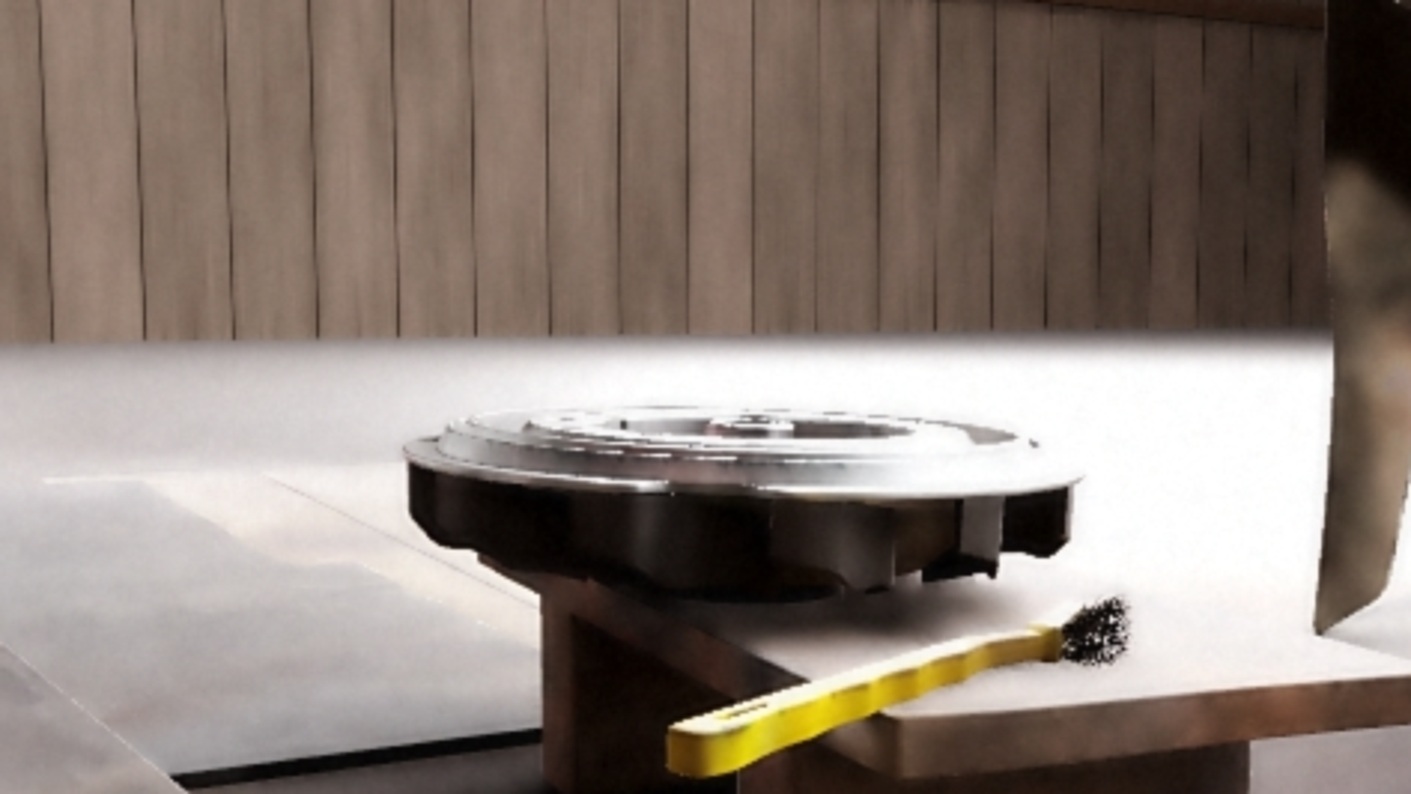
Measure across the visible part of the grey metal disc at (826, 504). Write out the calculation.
True size ≈ 20.0 cm
Edges: (408, 504), (1073, 504)
Size in the image = 1073 - 408 = 665 px
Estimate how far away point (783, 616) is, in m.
0.529
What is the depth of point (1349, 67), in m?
0.897
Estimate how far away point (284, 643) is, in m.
0.862
